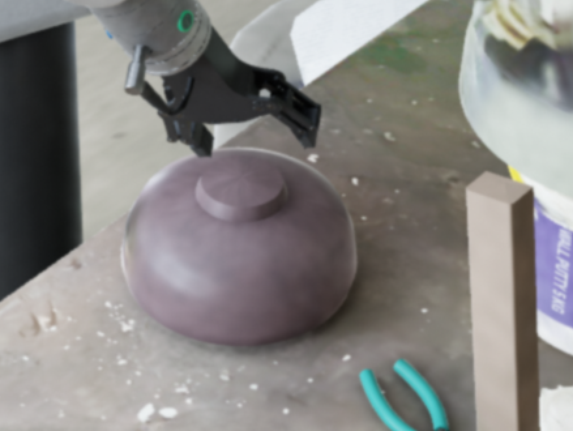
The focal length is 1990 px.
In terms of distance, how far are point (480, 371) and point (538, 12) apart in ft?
1.317

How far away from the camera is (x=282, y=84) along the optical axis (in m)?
1.339

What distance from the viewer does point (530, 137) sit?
54.31 inches

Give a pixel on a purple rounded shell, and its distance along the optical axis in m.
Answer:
(222, 265), 1.501 m

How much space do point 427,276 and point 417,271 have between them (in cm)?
1.0

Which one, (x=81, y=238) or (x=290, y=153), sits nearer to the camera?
(x=290, y=153)

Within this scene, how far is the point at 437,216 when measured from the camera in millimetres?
1666

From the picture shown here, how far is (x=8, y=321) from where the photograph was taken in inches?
60.83

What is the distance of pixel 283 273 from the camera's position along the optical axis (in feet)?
4.935

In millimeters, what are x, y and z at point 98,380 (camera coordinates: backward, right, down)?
(-1500, -142, 125)

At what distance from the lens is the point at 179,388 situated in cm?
149.7

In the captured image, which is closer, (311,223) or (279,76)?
(279,76)

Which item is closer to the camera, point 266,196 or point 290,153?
point 266,196

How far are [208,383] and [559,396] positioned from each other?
30.6 centimetres

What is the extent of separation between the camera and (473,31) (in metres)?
1.443

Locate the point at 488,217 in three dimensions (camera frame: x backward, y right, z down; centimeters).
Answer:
(-103.7, 10.6, 0.1)

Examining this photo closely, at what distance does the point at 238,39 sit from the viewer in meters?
3.089

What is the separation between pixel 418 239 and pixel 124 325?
0.262m
